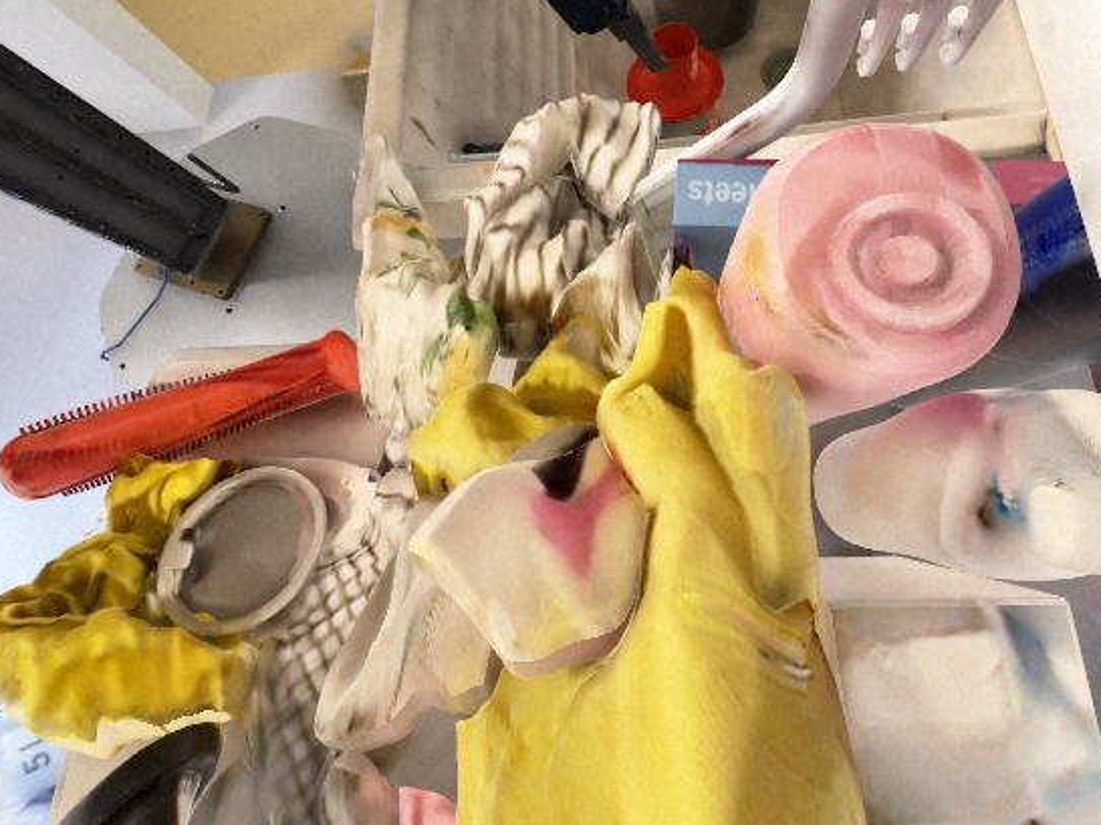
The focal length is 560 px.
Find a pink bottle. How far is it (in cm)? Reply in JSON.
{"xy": [791, 234], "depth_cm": 12.6}
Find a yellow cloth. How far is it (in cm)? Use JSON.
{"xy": [83, 666], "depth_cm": 28.2}
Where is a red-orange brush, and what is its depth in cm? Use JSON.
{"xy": [51, 450], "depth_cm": 36.4}
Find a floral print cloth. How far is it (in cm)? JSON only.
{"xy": [402, 289], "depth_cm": 27.0}
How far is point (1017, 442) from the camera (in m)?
0.131
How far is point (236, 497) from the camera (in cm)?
36.2
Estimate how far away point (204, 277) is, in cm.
94.1
